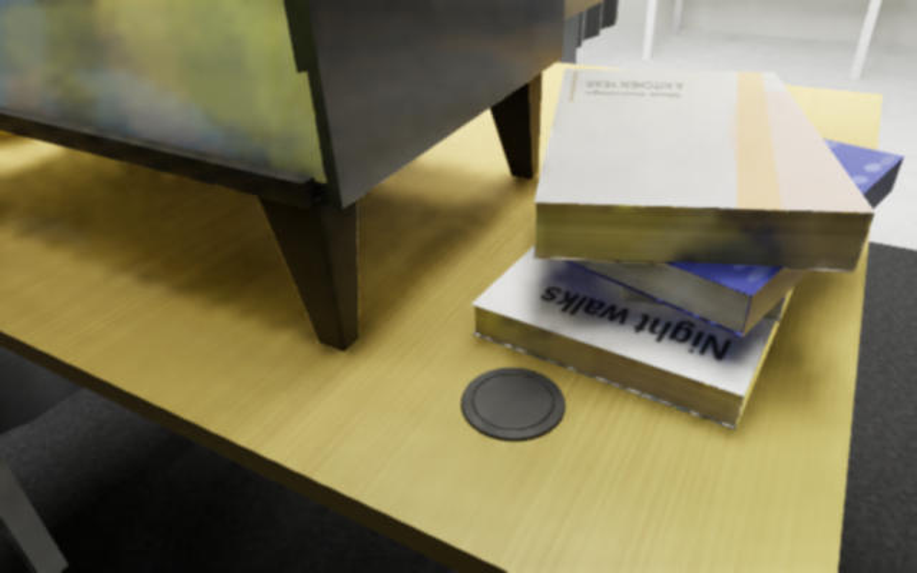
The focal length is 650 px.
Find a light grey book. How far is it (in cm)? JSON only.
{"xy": [695, 146], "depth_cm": 36.2}
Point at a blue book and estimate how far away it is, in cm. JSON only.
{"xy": [714, 302], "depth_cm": 31.2}
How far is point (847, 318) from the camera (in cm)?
38.4
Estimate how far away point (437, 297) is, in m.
0.421
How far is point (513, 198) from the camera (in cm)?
53.6
